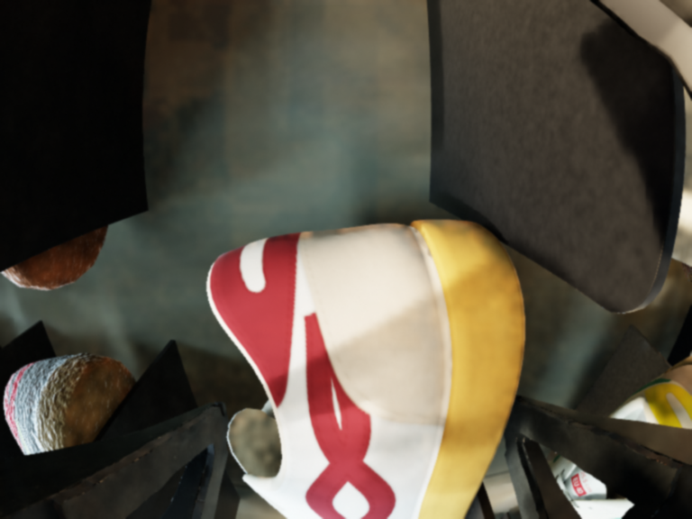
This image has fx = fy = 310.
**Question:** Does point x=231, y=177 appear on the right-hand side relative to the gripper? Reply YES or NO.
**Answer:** NO.

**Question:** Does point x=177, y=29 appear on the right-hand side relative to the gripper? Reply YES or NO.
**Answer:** NO.

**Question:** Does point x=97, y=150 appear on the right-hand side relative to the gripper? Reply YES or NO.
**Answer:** NO.

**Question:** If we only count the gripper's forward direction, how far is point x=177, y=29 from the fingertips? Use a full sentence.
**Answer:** The forward distance from the fingertips along the approach axis to point x=177, y=29 is 7.6 cm.

